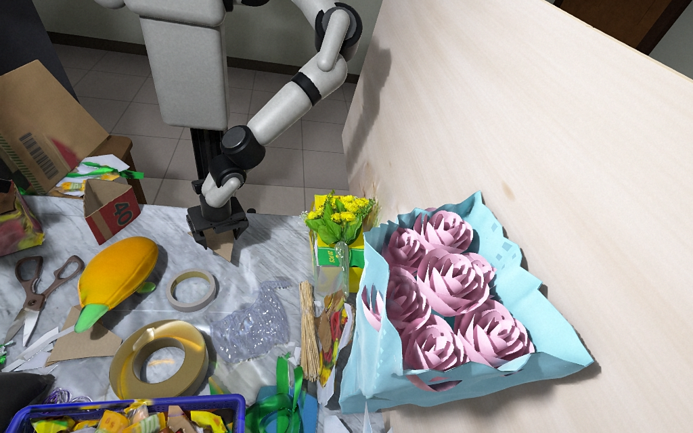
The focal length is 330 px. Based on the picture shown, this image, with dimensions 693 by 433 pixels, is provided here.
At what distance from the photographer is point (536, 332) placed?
0.971 ft

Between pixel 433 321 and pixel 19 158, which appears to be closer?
pixel 433 321

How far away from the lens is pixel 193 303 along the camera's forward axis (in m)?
0.672

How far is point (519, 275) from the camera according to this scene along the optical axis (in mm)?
313

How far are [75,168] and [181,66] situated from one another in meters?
0.449

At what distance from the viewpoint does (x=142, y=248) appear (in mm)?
689

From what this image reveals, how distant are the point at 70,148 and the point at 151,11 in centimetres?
48.5

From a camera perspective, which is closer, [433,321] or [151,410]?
[433,321]

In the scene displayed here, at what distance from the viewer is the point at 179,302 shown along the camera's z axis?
66.8 cm

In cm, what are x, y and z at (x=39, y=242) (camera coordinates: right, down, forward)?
(-66.1, 5.6, 71.8)

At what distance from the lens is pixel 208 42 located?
0.768 meters

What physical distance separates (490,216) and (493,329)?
0.442 ft

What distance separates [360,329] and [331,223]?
329mm

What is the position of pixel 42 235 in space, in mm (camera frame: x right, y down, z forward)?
(-673, 43, 738)

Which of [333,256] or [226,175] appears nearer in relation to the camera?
[226,175]

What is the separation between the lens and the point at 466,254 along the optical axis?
37.3 cm

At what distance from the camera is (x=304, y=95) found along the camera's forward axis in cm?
60.3
